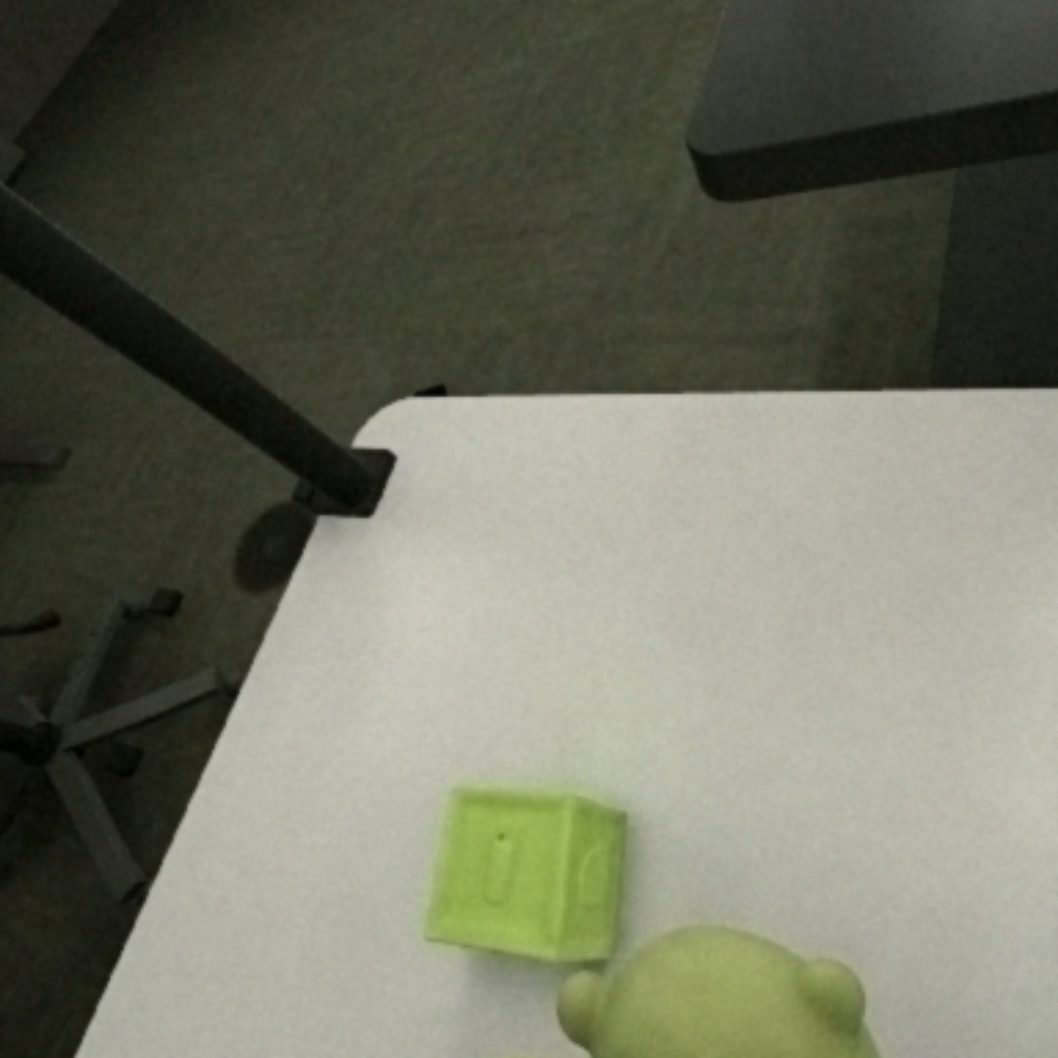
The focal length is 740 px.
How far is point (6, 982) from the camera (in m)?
1.418
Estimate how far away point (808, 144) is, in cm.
29.7
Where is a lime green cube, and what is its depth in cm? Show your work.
Location: (497, 872)
Edges: (435, 865), (622, 882)
Span in the image = √((622 − 435)² + (882 − 865)²) = 188 px
True span ≈ 7.4 cm
Distance from the camera = focal length × true span / span in the image = 740 × 7.4 / 188 = 29.1 cm
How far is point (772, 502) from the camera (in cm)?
34.8
